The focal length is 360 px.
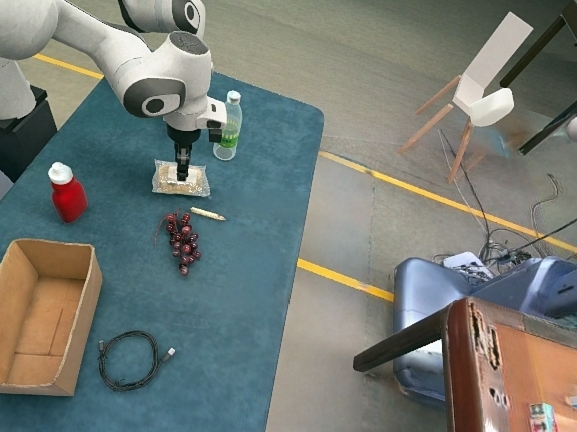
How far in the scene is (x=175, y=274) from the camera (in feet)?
2.717

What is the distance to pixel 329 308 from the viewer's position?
68.05 inches

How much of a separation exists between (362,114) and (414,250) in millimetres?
1083

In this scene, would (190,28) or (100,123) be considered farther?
(100,123)

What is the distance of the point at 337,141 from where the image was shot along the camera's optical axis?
239.0 centimetres

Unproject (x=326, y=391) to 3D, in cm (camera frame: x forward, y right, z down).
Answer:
(152.0, 15.4, 72.8)

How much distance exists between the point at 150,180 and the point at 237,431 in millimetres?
627

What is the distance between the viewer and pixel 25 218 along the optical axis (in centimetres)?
79.7

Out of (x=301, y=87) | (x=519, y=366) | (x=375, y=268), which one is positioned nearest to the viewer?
(x=519, y=366)

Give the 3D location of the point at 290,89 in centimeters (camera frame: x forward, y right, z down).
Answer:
(255.3, 0.8, -88.6)

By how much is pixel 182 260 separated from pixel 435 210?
187.3cm

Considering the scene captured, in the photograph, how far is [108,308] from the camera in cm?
74.7

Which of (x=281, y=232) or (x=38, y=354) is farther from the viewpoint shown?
(x=281, y=232)

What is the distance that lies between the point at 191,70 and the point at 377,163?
1903mm

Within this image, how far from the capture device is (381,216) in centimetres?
213.9

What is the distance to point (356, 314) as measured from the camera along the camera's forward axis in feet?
5.748

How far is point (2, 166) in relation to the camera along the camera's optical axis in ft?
3.469
